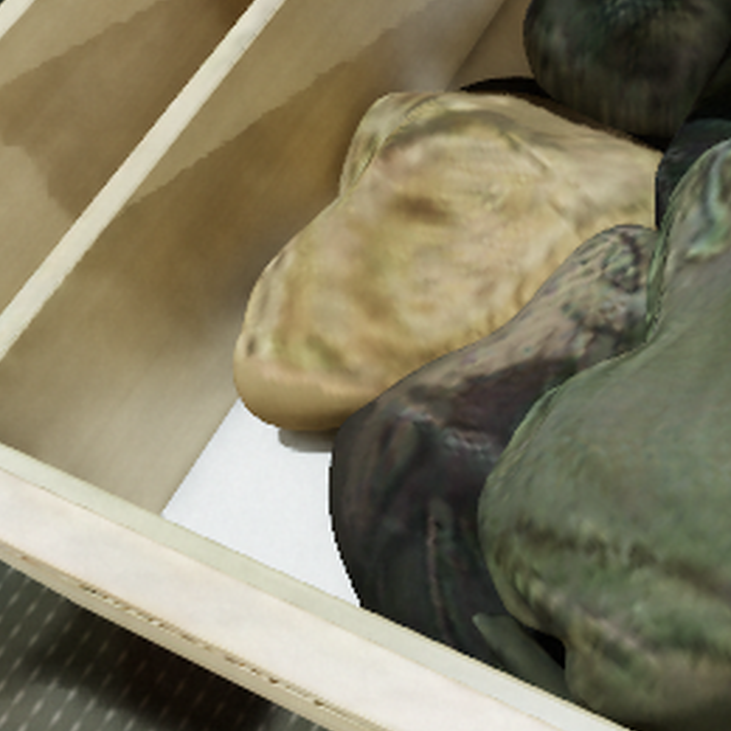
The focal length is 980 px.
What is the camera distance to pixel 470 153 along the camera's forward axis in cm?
45.9

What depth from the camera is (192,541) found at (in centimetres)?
33.2

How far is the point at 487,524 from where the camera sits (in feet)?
1.01

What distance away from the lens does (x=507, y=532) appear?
11.70 inches

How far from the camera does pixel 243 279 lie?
0.50 metres

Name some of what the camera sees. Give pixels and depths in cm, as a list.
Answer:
- tan garment (487,167): 45.8 cm
- dark grey garment (589,32): 49.7 cm

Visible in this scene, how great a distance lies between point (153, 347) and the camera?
46.1 centimetres

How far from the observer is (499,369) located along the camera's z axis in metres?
0.43

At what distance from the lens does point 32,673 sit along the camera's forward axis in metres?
1.10
